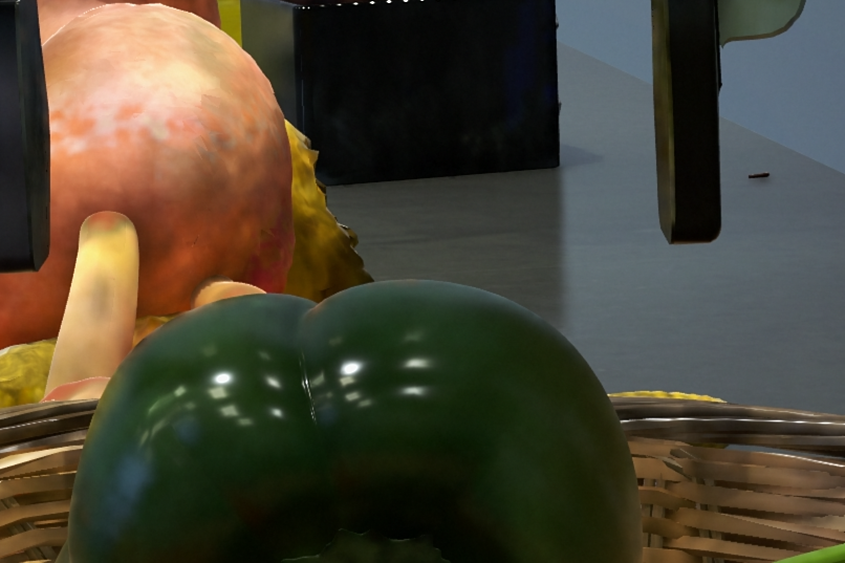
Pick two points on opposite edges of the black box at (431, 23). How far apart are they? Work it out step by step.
Actual span ≈ 13.4 cm
Edges: (241, 39), (556, 14)
Span in the image = √((556 − 241)² + (39 − 14)²) = 316 px
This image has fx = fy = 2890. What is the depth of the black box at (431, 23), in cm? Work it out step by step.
Distance = focal length × actual span / span in the image = 2890 × 13.4 / 316 = 122.6 cm
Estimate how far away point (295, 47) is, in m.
1.113
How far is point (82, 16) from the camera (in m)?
0.707
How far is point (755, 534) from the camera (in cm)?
42.1
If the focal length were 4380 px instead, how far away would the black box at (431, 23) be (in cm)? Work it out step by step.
Distance = focal length × actual span / span in the image = 4380 × 13.4 / 316 = 185.7 cm
